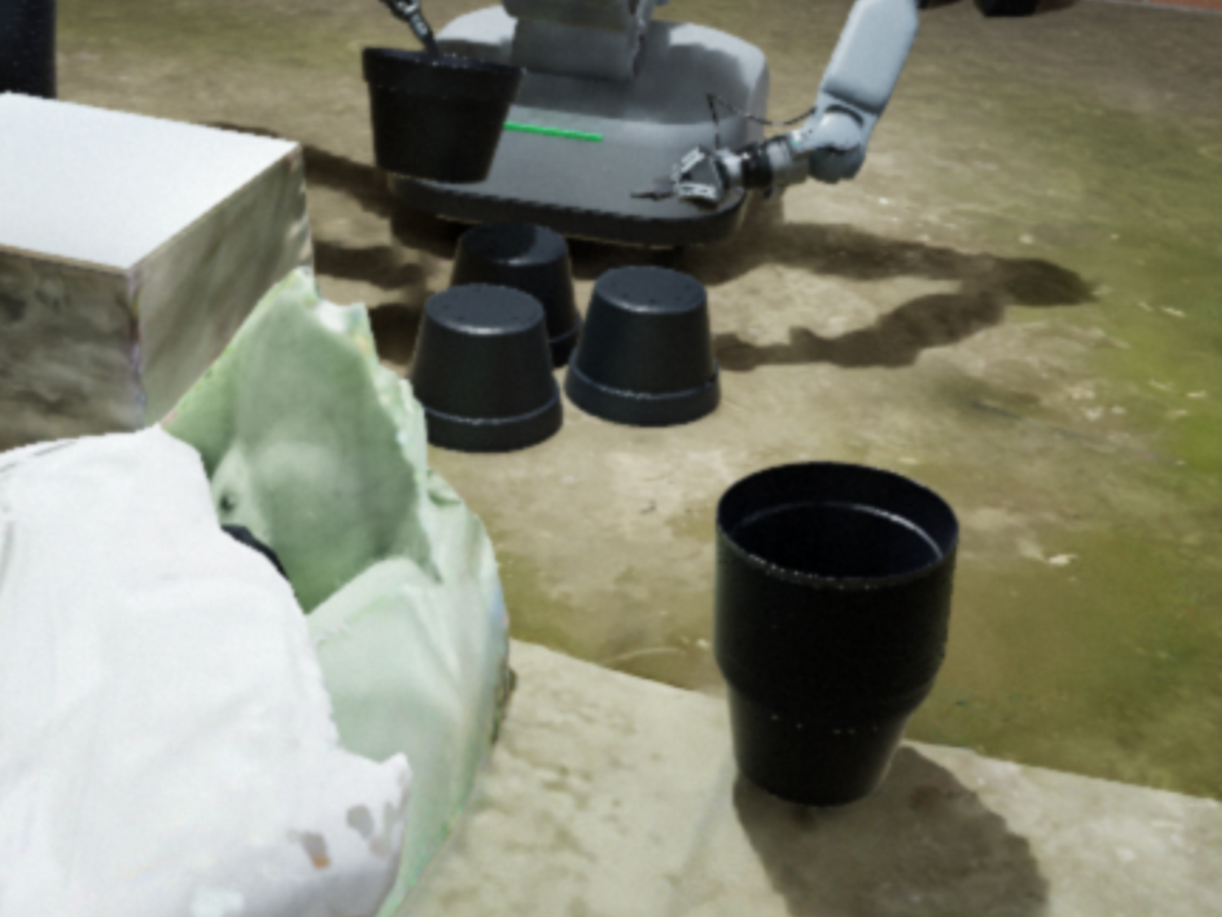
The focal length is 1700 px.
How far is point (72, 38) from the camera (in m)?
3.623
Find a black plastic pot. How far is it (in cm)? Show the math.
Location: (462, 397)
Edges: (483, 285), (483, 452)
Size in the image = 452 - 285 = 167 px
Actual size: about 22.9 cm
Distance from the camera = focal length * actual size / size in the image = 1700 * 22.9 / 167 = 233.1 cm
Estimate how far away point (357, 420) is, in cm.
165.3
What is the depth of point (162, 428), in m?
1.721
